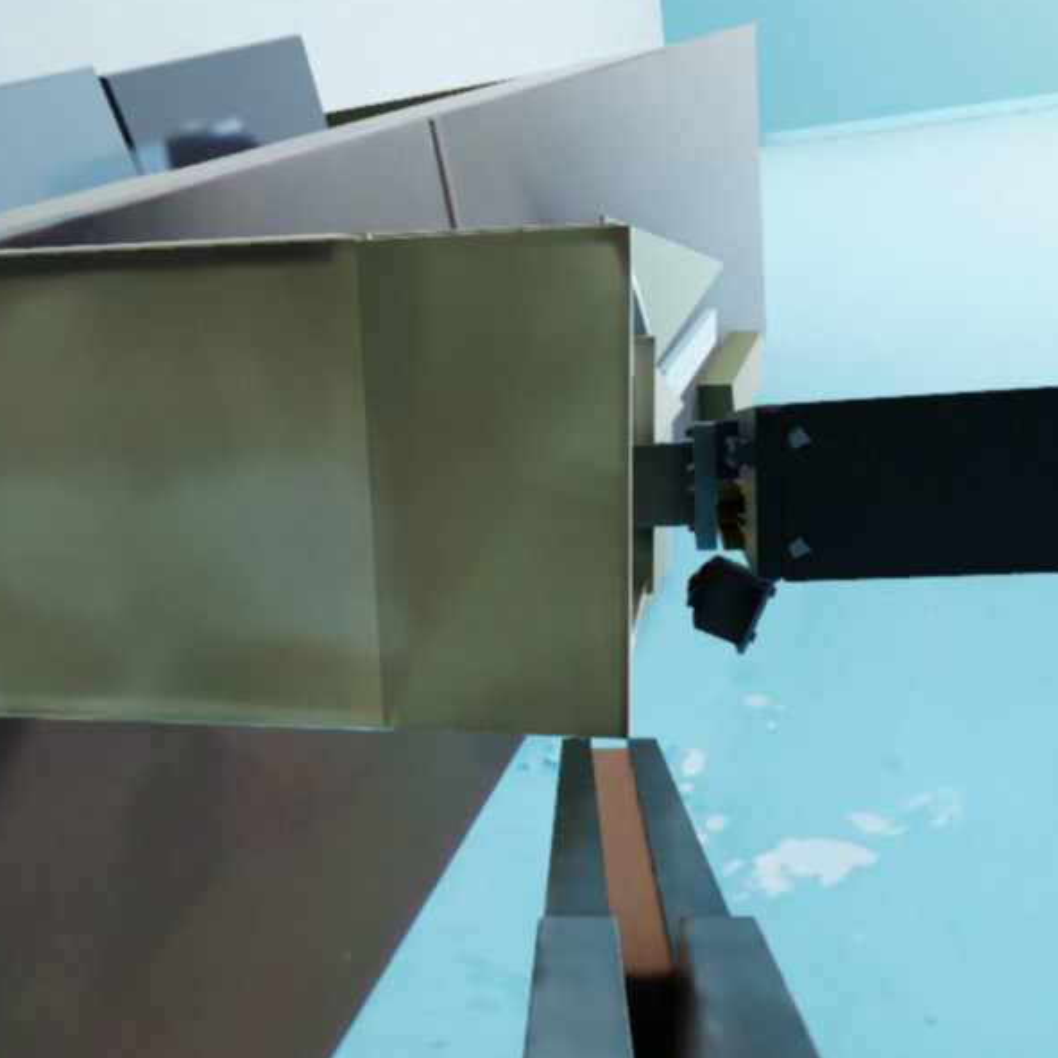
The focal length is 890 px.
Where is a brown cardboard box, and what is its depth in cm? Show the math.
Pixel: (101, 441)
Edge pixels: (259, 238), (259, 726)
Span in pixels = 726 − 238 = 488 px
True span ≈ 8.7 cm
Distance from the camera = focal length × true span ÷ span in pixels = 890 × 8.7 ÷ 488 = 15.9 cm
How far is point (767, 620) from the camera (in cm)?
75.7
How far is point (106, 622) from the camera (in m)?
0.169
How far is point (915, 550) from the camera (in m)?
0.215
